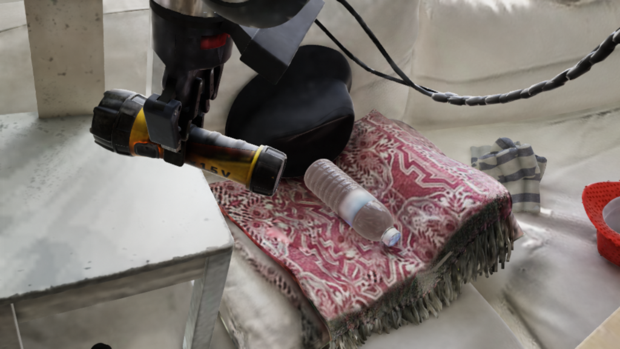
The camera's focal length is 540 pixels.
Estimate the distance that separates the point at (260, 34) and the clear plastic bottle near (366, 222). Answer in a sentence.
The vector from the point at (260, 34) to the clear plastic bottle near (366, 222) has a length of 461 mm.
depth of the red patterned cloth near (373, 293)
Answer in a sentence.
The camera sees the red patterned cloth near (373, 293) at a depth of 785 mm.
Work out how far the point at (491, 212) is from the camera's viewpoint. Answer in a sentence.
The scene depth at the point at (491, 212) is 814 mm.
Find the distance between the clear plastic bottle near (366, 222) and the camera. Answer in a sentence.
The clear plastic bottle near (366, 222) sits 832 mm from the camera.
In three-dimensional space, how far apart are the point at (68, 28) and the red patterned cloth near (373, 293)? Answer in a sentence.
The point at (68, 28) and the red patterned cloth near (373, 293) sit about 534 mm from each other.
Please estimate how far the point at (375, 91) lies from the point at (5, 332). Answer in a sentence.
The actual distance between the point at (375, 91) and the point at (5, 332) is close to 780 mm.
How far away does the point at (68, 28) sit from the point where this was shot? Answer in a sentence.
From the look of it, the point at (68, 28) is 644 mm from the camera.
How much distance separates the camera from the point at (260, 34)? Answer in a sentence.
From the viewpoint of this photo, the point at (260, 34) is 429 mm away.
